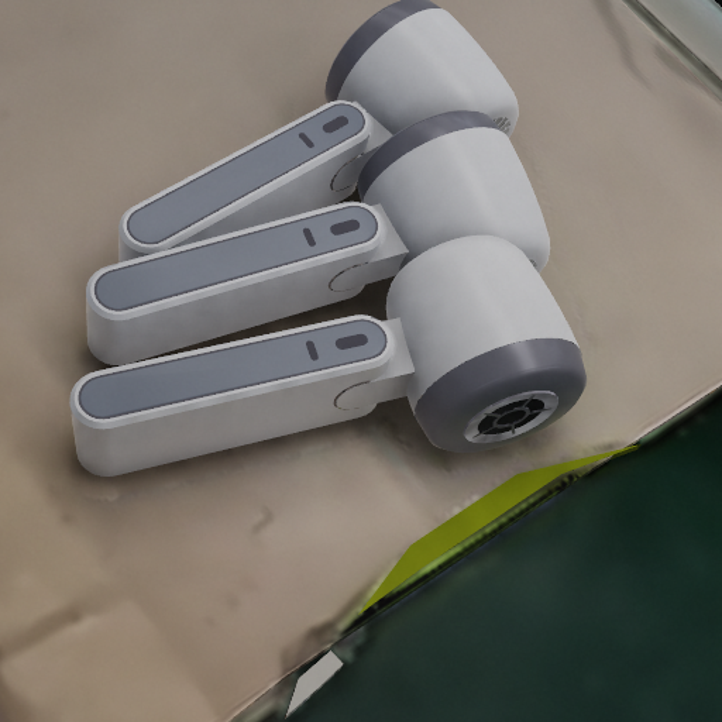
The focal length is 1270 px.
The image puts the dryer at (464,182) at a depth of 17.4 inches.
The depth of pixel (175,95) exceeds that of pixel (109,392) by 4.8 inches.
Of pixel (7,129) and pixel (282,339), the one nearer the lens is pixel (282,339).
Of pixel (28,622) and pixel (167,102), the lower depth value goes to pixel (28,622).
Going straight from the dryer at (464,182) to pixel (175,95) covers 5.5 inches.
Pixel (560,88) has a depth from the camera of 22.2 inches.
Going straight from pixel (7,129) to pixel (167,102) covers 2.5 inches.
